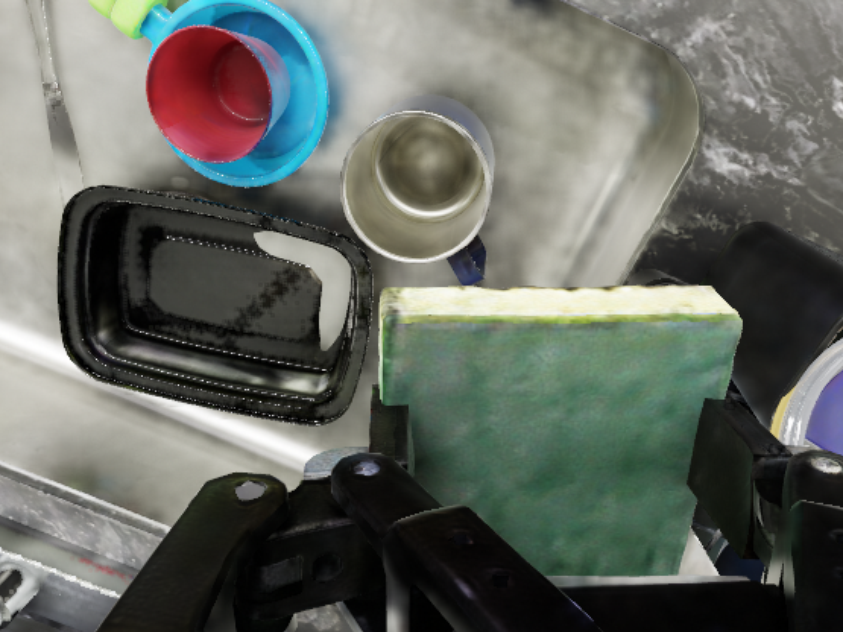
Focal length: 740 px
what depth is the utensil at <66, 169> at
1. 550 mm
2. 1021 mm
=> 1. 550 mm
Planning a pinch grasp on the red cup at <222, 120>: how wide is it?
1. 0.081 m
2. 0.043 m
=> 1. 0.081 m
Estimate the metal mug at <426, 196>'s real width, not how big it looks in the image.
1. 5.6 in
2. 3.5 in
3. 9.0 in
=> 2. 3.5 in
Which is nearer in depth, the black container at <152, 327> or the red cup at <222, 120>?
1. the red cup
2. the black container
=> 1. the red cup
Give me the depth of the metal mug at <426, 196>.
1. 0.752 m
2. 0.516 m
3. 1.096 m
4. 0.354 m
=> 2. 0.516 m
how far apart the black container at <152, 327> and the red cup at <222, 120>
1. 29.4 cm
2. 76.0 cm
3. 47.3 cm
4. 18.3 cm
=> 4. 18.3 cm
